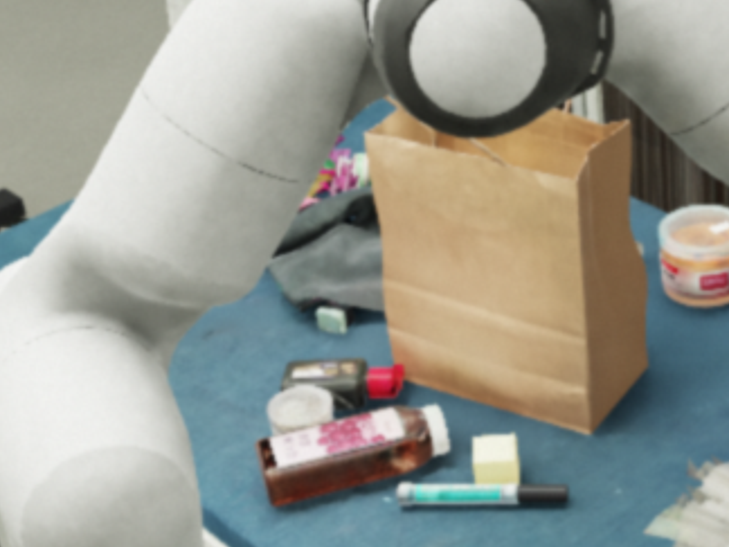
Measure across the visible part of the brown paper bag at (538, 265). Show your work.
True size ≈ 22.8 cm
Opposite edges: (382, 265), (645, 265)
Size in pixels = 645 - 382 = 263 px
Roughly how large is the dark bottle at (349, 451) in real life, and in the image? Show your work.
True size ≈ 14.4 cm
Opposite edges: (261, 475), (429, 431)
Size in pixels = sqrt((429 - 261)^2 + (475 - 431)^2) = 174 px
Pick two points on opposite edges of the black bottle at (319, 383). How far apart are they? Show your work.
True size ≈ 7.6 cm
Opposite edges: (281, 383), (368, 383)
Size in pixels = 368 - 281 = 87 px
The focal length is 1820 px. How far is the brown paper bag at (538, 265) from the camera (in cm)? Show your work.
Distance = focal length * true size / size in pixels = 1820 * 22.8 / 263 = 157.8 cm
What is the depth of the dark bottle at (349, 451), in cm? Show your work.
Distance = focal length * true size / size in pixels = 1820 * 14.4 / 174 = 150.6 cm
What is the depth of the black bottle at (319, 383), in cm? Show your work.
Distance = focal length * true size / size in pixels = 1820 * 7.6 / 87 = 159.0 cm
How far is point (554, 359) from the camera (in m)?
1.525
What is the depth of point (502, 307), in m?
1.530
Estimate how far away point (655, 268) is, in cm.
176.2
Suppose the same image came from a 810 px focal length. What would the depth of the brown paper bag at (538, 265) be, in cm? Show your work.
Distance = focal length * true size / size in pixels = 810 * 22.8 / 263 = 70.2 cm
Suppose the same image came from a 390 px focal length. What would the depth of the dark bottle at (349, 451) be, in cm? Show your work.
Distance = focal length * true size / size in pixels = 390 * 14.4 / 174 = 32.3 cm
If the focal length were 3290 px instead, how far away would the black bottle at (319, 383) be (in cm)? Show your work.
Distance = focal length * true size / size in pixels = 3290 * 7.6 / 87 = 287.4 cm
